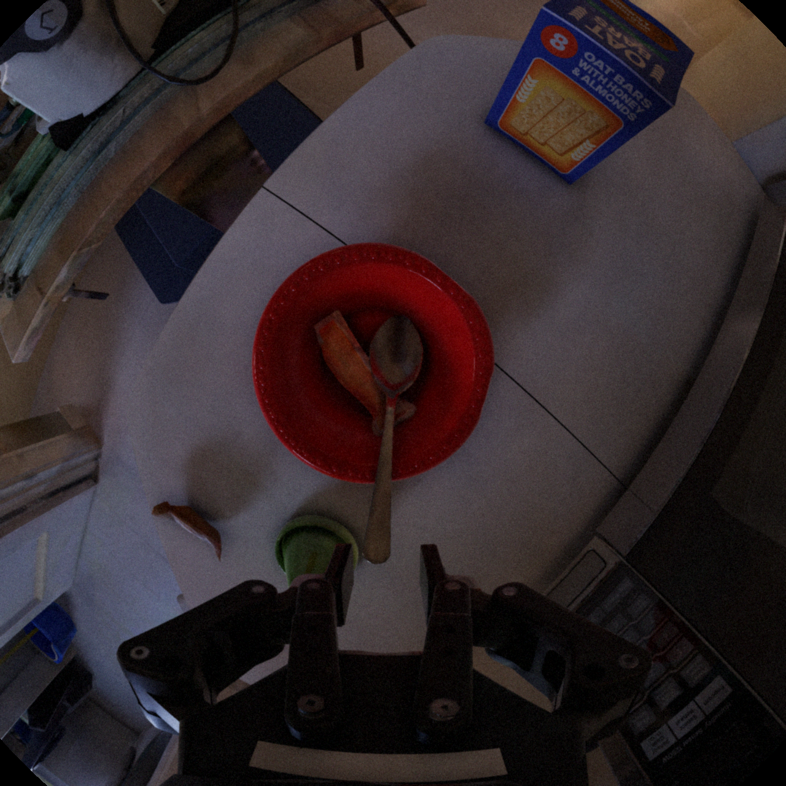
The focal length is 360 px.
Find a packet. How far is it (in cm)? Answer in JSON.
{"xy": [352, 378], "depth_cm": 24.4}
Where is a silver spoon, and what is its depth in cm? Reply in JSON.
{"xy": [393, 378], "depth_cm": 25.4}
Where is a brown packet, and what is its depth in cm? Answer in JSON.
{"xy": [179, 517], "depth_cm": 24.9}
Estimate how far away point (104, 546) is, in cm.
105.8
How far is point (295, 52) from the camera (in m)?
0.22
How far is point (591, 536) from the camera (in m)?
0.29
